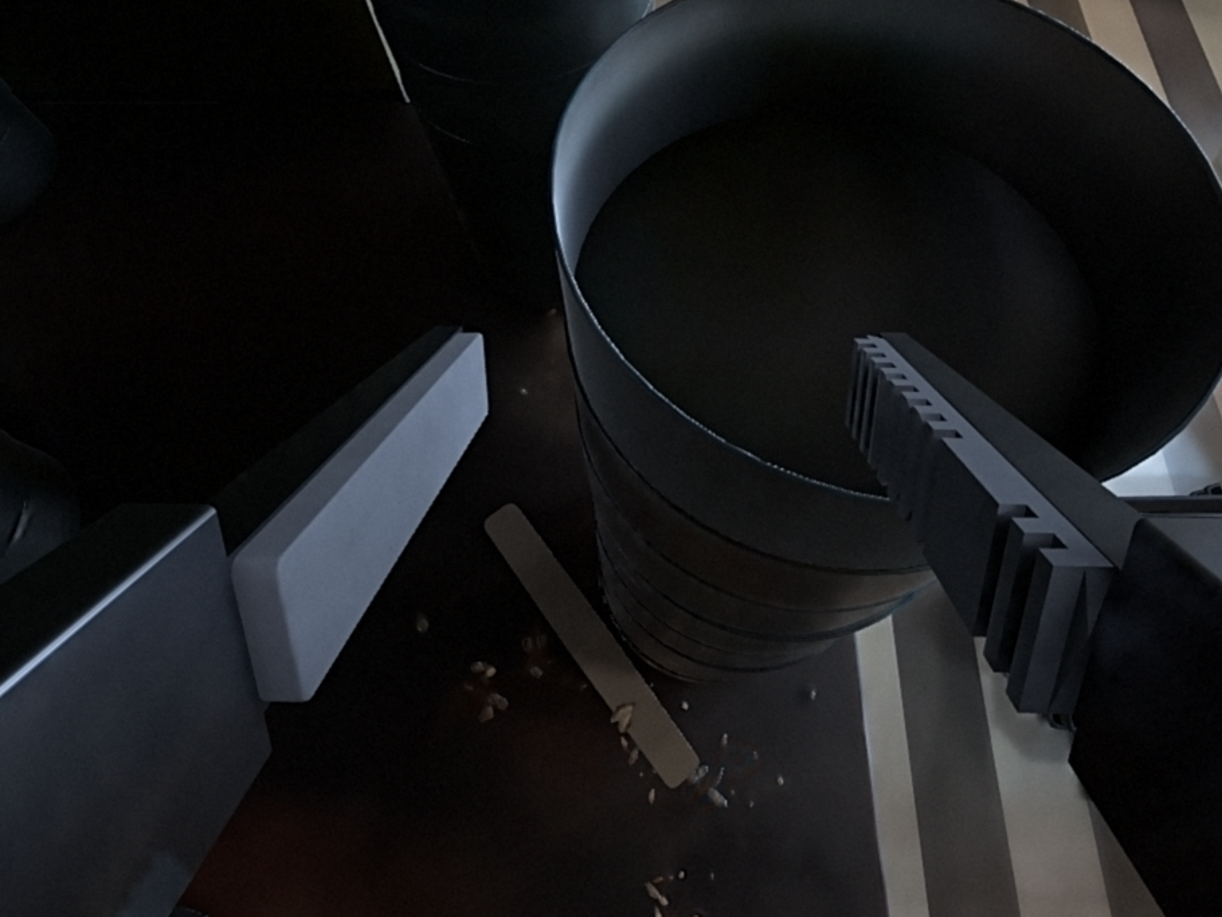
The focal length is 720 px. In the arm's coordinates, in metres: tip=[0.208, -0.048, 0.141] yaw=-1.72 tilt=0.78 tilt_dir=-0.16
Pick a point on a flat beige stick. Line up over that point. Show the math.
Flat beige stick: at (576, 624)
Spot straight below the gripper: (659, 589)
Error right in the picture: about -0.057 m
Error up in the picture: about 0.015 m (measured in the arm's xy plane; from this camera angle, the point appears below the landing spot)
Picture right, in the arm's axes = (cos(yaw), sin(yaw)) = (cos(-1.72), sin(-1.72)) = (-0.149, -0.989)
Picture up, in the arm's axes = (-sin(yaw), cos(yaw)) = (0.989, -0.149)
Move = error right * picture right + error up * picture up = -0.057 * (-0.149, -0.989) + 0.015 * (0.989, -0.149) = (0.023, 0.054) m
Target = tip + move = (0.208, -0.048) + (0.023, 0.054) = (0.231, 0.006) m
Length of the move = sqrt(0.023^2 + 0.054^2) = 0.059 m
Lined up already (within 0.02 m)? 0.059 >= 0.02, so no
